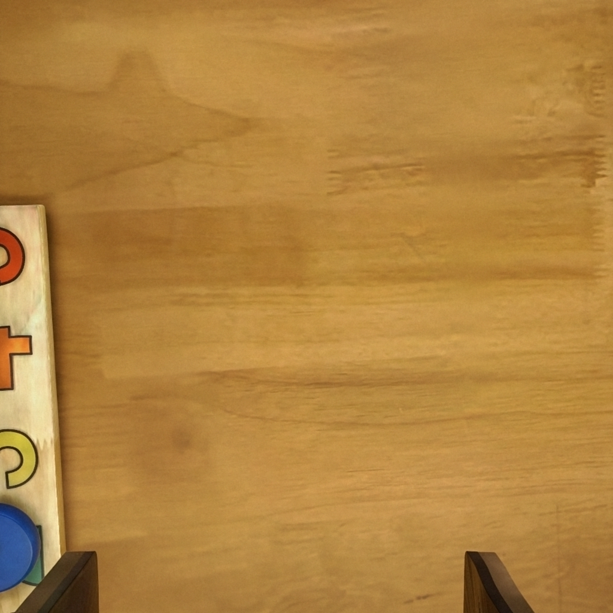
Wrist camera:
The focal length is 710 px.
Q: Say the move that gets the fingers lined up with the point at (x=310, y=6). (Unit: cm) A rough figure will do.
A: 1 cm to the right and 19 cm up
Q: You're looking through the wrist camera. How would you move to aim straight at the point at (x=110, y=175) (cm)? A rough figure will do.
A: 8 cm to the left and 11 cm up
Q: Shift needed to aim at the point at (x=272, y=26), excluding any forward motion (cm)? A rough figure will do.
A: 1 cm to the left and 18 cm up
